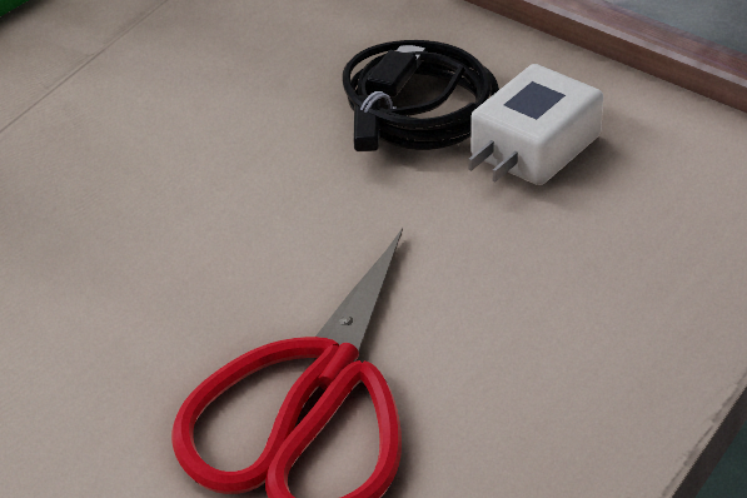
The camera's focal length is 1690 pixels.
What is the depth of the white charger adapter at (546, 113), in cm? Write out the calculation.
Real size ≈ 5.4 cm
Edges: (490, 163), (583, 82)
Size in pixels = √((583 − 490)² + (163 − 82)²) = 123 px
Depth = focal length × real size ÷ size in pixels = 1690 × 5.4 ÷ 123 = 74.2 cm
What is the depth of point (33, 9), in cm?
86.2
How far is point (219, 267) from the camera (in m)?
0.71
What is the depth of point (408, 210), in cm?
72.7
